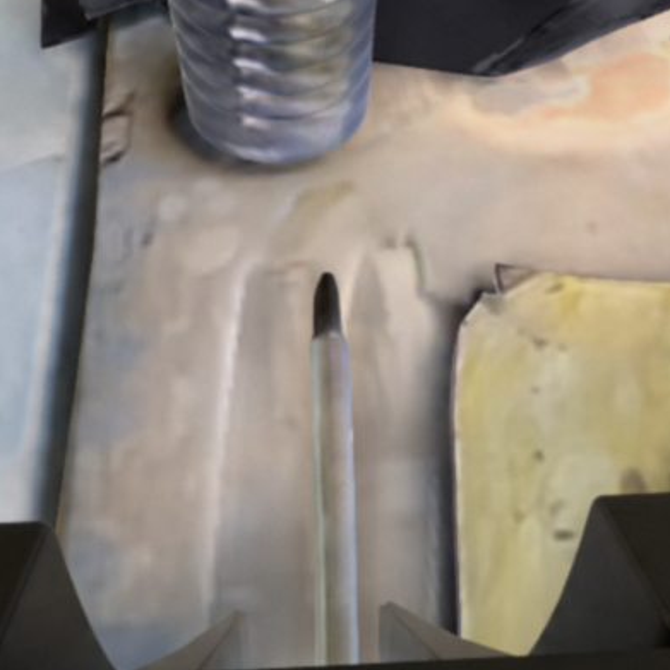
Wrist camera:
the pale grey pen @ (333, 592) depth estimate: 0.175m
spatial distance the pale grey pen @ (333, 592) to point (502, 362): 0.070m
point (192, 545) camera distance: 0.188m
3D distance between point (588, 333) and point (194, 643): 0.132m
distance point (216, 48) to point (189, 269): 0.061m
